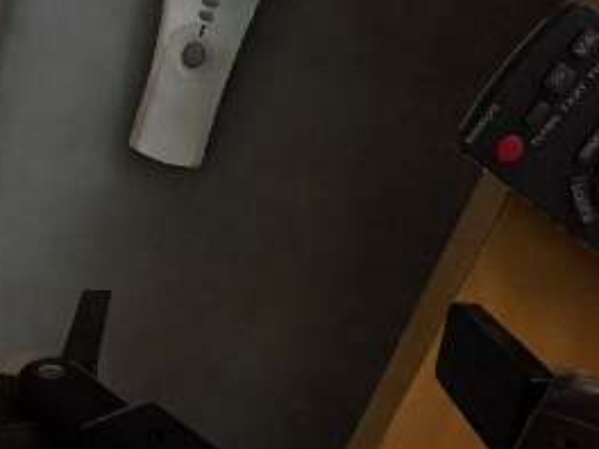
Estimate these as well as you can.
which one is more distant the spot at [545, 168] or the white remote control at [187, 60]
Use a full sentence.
Between the spot at [545, 168] and the white remote control at [187, 60], the one lying at greater depth is the white remote control at [187, 60].
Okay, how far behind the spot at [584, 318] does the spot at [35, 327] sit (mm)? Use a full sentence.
Along the depth axis, the spot at [35, 327] lies beyond the spot at [584, 318] by 199 millimeters.
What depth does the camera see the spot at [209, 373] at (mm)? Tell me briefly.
The spot at [209, 373] sits 489 millimeters from the camera.
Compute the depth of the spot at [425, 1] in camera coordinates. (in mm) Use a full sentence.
The spot at [425, 1] lies at roughly 438 millimeters from the camera.
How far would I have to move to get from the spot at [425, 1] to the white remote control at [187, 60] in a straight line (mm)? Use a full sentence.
The distance from the spot at [425, 1] to the white remote control at [187, 60] is 155 millimeters.
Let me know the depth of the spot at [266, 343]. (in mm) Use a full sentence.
Relative to the camera, the spot at [266, 343] sits at a depth of 490 millimeters.
